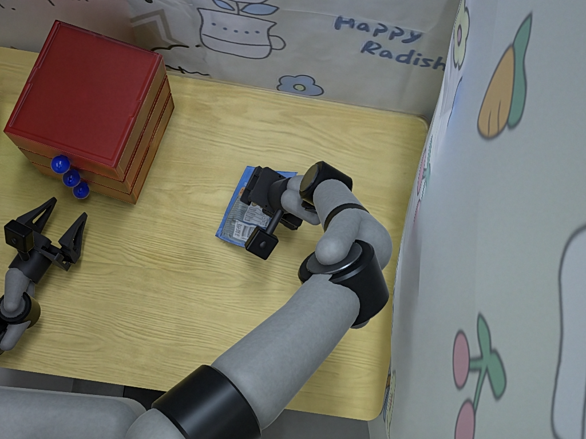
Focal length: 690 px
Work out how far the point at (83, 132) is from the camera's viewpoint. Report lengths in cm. Maybe 110.5 cm.
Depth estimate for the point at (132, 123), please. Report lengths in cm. About 111.4 cm from the camera.
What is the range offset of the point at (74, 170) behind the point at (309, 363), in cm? The gap is 52.7 cm.
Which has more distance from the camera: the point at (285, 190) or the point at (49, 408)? The point at (285, 190).
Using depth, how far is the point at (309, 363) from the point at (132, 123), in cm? 60.7 cm or so.
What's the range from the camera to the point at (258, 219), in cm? 124.7 cm, roughly.
